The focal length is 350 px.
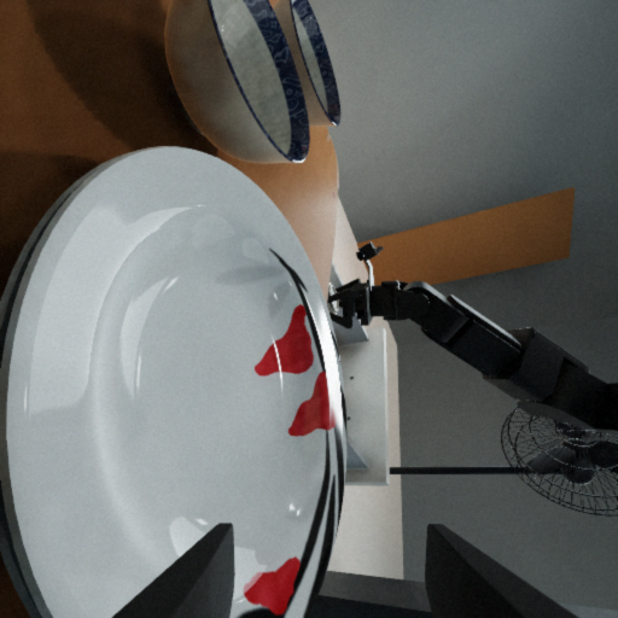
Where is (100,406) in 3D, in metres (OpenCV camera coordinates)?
(-0.066, 0.031, 0.110)

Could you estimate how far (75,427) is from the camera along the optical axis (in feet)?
0.301

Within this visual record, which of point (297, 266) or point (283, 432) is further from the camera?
point (297, 266)

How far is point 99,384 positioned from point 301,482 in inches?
5.74

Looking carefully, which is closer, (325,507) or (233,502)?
(233,502)

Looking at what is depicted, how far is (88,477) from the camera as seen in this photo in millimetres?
93

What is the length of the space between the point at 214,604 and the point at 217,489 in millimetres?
121

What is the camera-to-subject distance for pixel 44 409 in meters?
0.083

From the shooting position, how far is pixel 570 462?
55.61 inches

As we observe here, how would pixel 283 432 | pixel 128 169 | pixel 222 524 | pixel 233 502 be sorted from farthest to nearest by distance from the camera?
pixel 283 432 → pixel 233 502 → pixel 128 169 → pixel 222 524

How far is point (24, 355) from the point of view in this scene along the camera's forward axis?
8.0 centimetres

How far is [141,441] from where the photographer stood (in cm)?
13.3

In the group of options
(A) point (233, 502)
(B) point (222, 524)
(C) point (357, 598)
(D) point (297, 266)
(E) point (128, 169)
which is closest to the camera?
(B) point (222, 524)

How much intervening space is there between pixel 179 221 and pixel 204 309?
0.165 feet

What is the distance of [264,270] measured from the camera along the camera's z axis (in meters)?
0.229

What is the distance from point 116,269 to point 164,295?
0.044m

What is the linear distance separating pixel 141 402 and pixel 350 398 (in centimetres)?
66.3

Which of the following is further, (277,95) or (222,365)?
(277,95)

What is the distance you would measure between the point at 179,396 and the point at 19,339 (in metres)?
0.085

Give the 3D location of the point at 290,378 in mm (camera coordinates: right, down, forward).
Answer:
(-13, 49, 247)

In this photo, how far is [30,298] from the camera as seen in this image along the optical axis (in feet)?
0.272

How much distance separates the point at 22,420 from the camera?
77mm

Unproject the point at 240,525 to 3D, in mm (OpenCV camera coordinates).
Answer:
(-33, 105, 169)
